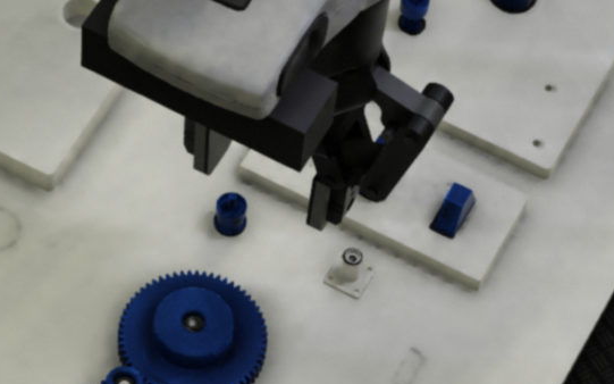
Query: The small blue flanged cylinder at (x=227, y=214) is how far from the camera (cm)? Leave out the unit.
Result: 136
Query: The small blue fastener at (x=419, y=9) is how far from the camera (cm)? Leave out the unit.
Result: 141
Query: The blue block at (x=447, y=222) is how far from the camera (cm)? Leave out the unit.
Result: 137
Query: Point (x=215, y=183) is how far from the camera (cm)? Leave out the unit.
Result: 139
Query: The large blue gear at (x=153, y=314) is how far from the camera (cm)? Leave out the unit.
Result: 134
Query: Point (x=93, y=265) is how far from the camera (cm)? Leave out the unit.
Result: 136
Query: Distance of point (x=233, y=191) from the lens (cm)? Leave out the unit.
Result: 139
